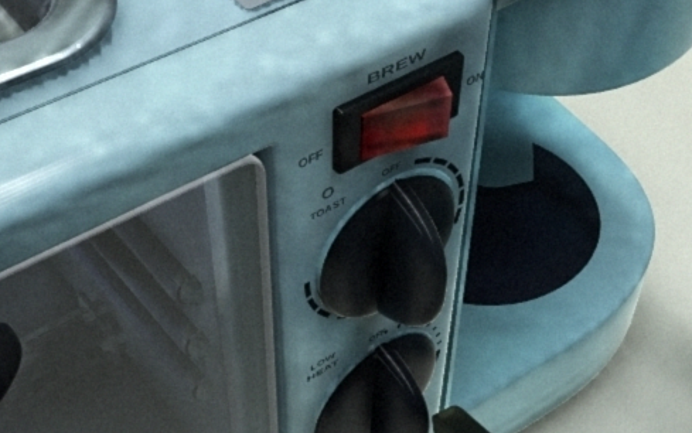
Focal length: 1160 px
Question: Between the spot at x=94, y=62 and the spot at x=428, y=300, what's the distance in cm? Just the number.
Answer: 8.5

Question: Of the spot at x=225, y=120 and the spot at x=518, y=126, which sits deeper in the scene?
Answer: spot at x=518, y=126

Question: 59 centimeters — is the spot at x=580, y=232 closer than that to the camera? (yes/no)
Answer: Yes

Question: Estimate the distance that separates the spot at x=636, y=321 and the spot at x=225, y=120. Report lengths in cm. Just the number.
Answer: 26.4

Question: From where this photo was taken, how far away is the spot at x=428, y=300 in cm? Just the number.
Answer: 24.4

